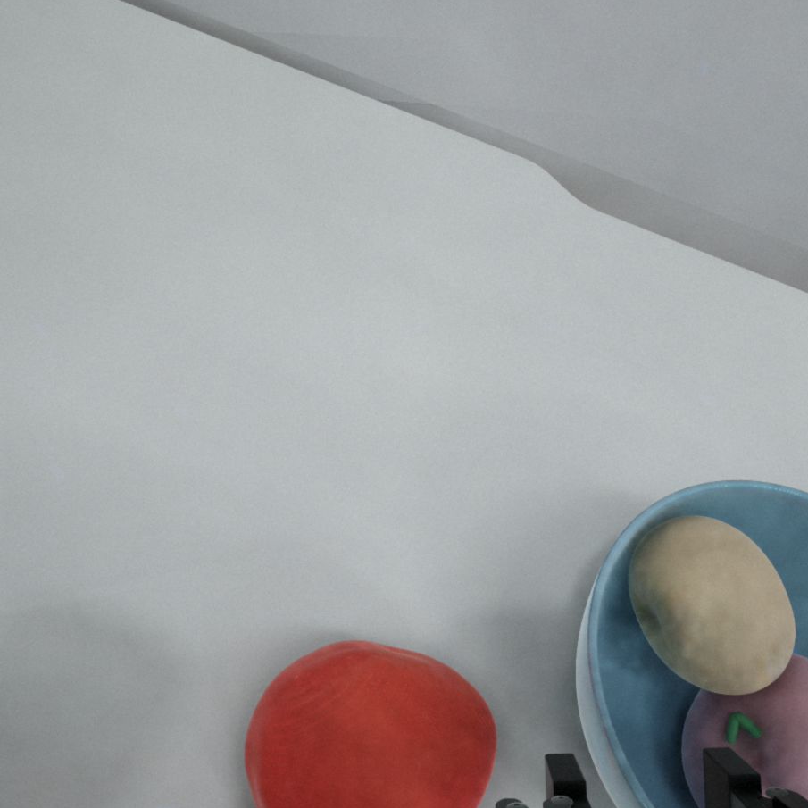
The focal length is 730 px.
Tell me whether the hand should shift up or down, as the wrist camera sees it, to point at the beige round fruit at x=737, y=627.
[1] down
[2] up
Answer: 2
left/right + up/down from the gripper's centerline to the red pear shaped fruit at x=388, y=740
[1] right by 7 cm and up by 0 cm
[2] left by 7 cm and up by 0 cm
Answer: 2
What three-part shift, in the hand's frame, reaches point x=669, y=358?
[1] left by 8 cm, up by 15 cm and forward by 22 cm
[2] right by 8 cm, up by 15 cm and forward by 22 cm
[3] right by 8 cm, down by 15 cm and forward by 22 cm
[4] left by 8 cm, down by 15 cm and forward by 22 cm
Answer: 2
I need to center on the beige round fruit at x=737, y=627. Shift left or right?
[1] left
[2] right
Answer: 2
